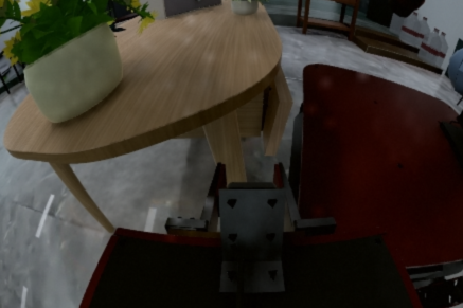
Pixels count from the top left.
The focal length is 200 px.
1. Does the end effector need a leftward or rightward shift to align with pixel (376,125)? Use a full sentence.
For alignment with pixel (376,125), the direction of travel is right.
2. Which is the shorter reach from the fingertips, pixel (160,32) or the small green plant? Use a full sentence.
If you compare pixel (160,32) and the small green plant, the one nearest the gripper jaws is pixel (160,32).
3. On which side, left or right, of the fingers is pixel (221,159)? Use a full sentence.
From the hand's current position, pixel (221,159) is to the left.
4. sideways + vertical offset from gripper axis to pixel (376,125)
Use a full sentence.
The sideways and vertical offset from the gripper's axis to pixel (376,125) is 25.5cm to the right and 1.8cm down.
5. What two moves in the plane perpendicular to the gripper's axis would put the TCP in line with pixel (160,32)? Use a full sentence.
The in-plane displacement from the gripper axis to pixel (160,32) amounts to 18.0cm to the left and 15.2cm up.
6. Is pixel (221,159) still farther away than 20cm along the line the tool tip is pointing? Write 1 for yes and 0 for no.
0
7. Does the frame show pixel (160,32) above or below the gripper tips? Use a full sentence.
Pixel (160,32) appears above the gripper tips in the frame.
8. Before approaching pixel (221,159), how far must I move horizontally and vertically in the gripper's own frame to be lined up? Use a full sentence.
In gripper coordinates, pointing the fingers straight at pixel (221,159) calls for a shift of 3.5cm to the left and 3.0cm down.
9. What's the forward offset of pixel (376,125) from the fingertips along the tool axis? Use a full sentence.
Ignoring sideways offset, pixel (376,125) is ahead of the fingertips along the gripper's pointing direction by 17.8cm.
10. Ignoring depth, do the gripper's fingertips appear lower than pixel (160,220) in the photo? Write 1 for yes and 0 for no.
0.
